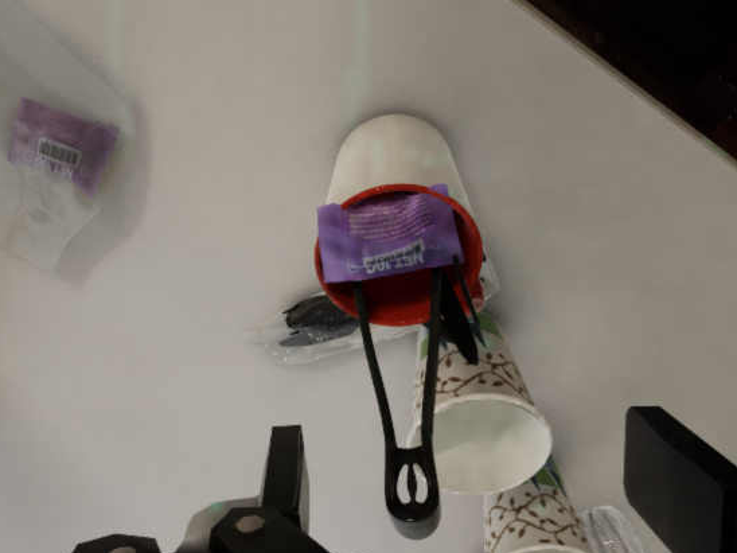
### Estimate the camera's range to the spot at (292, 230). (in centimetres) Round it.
50 cm

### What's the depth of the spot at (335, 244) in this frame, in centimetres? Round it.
38 cm

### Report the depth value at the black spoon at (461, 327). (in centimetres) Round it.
39 cm

